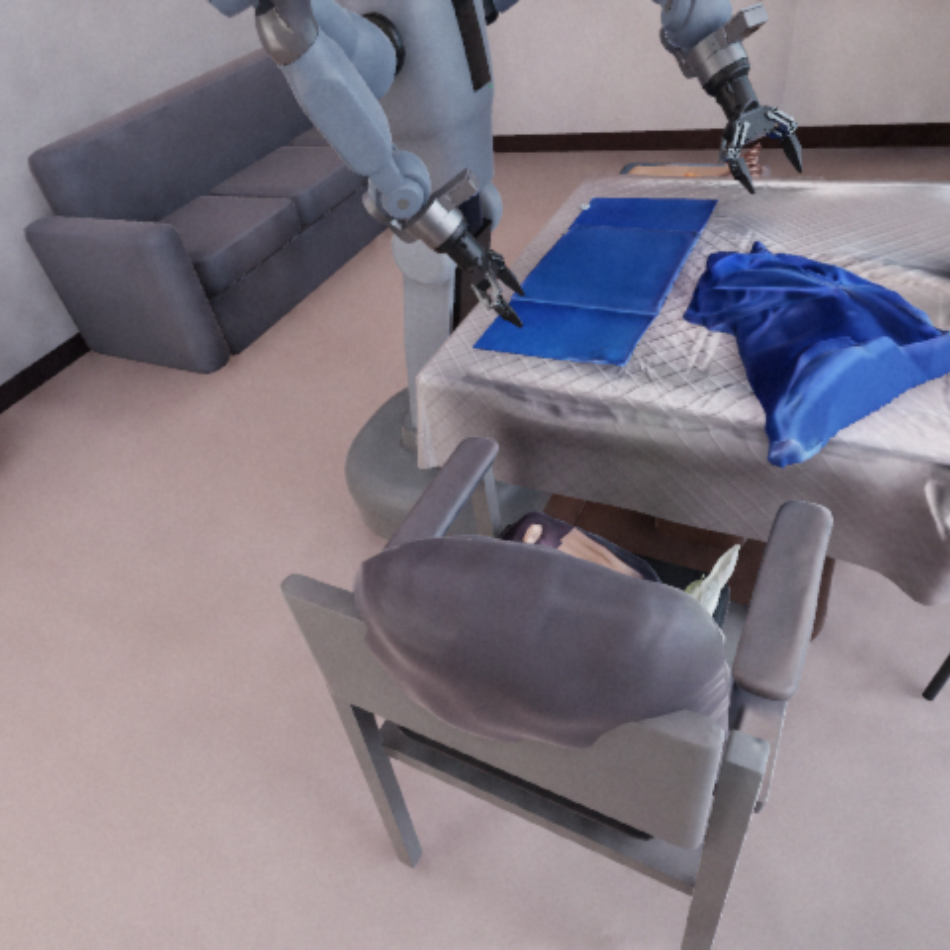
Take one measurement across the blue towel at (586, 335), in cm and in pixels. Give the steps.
Physical span ≈ 28.7 cm
Edges: (490, 324), (638, 342)
Apparent span = √((638 - 490)² + (342 - 324)²) = 149 px
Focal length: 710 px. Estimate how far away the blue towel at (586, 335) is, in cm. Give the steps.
Depth = focal length × physical span / apparent span = 710 × 28.7 / 149 = 136.8 cm
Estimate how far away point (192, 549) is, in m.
2.133
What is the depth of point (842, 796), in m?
1.323
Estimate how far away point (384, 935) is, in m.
1.283
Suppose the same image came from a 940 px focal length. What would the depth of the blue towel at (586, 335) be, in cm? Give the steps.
Depth = focal length × physical span / apparent span = 940 × 28.7 / 149 = 181.1 cm
